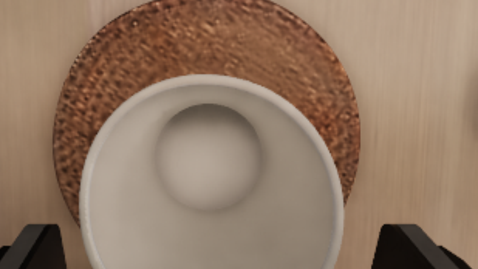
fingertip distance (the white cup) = 5.7 centimetres
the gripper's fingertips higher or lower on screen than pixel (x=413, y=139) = Lower
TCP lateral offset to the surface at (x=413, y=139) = Right 10.5 centimetres
